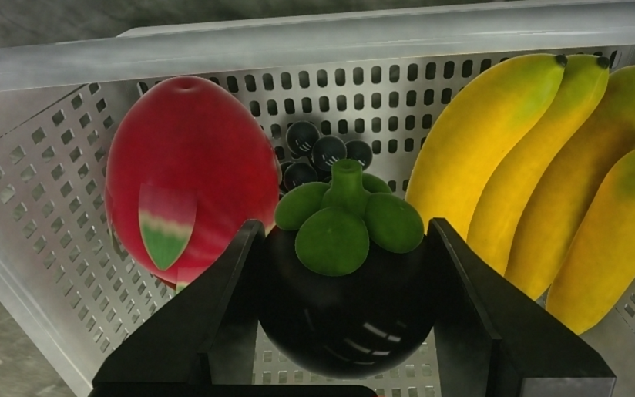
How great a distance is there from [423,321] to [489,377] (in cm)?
3.2

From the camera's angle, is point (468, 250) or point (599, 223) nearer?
point (468, 250)

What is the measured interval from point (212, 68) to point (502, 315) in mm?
107

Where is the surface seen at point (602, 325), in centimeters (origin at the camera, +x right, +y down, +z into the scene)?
(18.7, 8.3, 33.2)

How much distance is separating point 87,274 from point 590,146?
0.866 ft

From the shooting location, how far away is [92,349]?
27.8 centimetres

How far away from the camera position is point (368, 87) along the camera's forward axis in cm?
27.3

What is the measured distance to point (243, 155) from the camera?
23.1 cm

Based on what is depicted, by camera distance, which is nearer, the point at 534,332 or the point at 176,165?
the point at 534,332

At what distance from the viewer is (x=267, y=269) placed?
15.4 centimetres

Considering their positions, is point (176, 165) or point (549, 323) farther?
point (176, 165)

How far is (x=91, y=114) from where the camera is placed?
0.25 m

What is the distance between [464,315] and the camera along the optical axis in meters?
0.14

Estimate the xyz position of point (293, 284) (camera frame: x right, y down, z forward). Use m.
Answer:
(-0.007, 0.024, 0.146)

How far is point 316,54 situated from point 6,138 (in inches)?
5.43

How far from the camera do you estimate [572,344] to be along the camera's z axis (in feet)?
0.38

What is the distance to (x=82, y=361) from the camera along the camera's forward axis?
27.4cm
